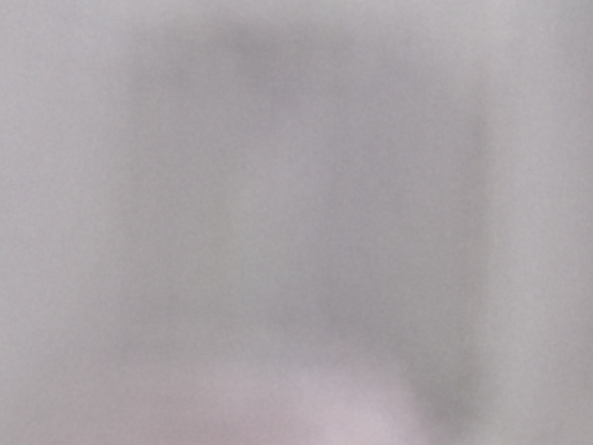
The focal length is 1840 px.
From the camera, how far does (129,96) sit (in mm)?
139

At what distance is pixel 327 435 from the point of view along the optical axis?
0.129 metres

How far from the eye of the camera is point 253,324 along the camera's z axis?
139 millimetres

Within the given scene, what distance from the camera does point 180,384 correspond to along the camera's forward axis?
135 mm

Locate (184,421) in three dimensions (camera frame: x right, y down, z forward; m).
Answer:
(-0.008, 0.014, 0.131)

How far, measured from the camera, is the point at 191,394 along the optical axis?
5.28 inches

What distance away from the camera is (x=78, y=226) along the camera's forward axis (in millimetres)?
134

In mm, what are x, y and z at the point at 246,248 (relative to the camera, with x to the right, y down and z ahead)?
(-4, 2, 140)

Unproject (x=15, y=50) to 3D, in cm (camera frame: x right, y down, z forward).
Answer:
(-1.9, -1.2, 12.7)

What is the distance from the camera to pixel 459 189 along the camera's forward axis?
4.85 inches

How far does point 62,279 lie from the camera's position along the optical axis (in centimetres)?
13.3

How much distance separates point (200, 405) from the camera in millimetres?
133
